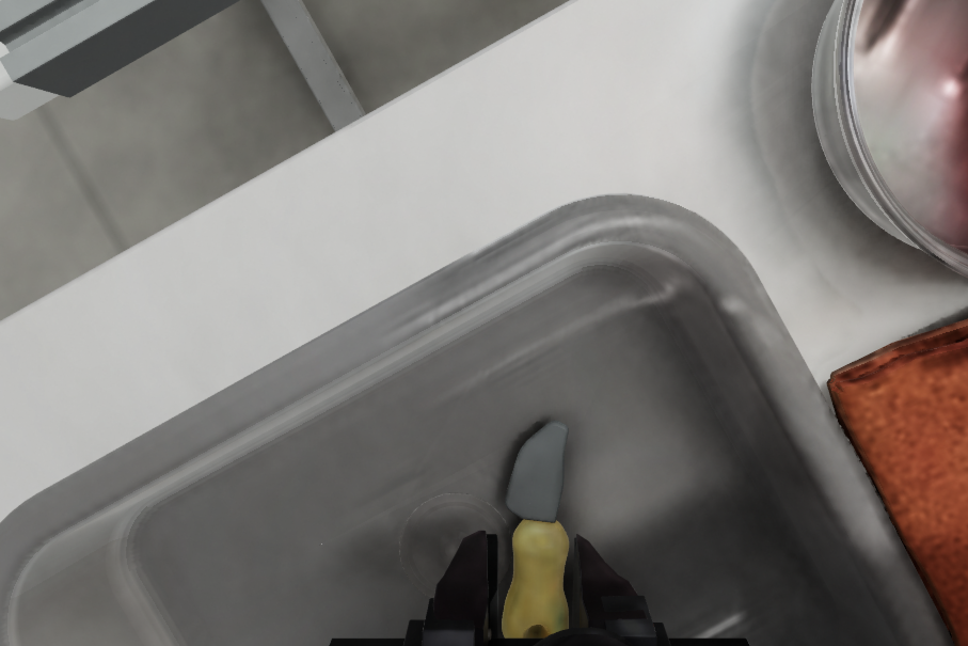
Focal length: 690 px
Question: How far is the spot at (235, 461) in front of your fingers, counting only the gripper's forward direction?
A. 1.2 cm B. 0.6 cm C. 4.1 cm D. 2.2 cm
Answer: D.

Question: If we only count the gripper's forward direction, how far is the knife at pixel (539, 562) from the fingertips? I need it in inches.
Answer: 0.4 in

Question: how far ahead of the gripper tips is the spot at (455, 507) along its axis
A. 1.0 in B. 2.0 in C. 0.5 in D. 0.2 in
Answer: A.

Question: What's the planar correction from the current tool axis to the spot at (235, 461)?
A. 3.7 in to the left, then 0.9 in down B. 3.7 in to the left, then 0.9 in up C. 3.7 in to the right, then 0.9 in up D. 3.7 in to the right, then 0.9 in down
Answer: B.

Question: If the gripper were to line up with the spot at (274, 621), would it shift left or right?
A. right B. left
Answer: B.

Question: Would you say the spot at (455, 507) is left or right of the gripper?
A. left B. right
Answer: A.

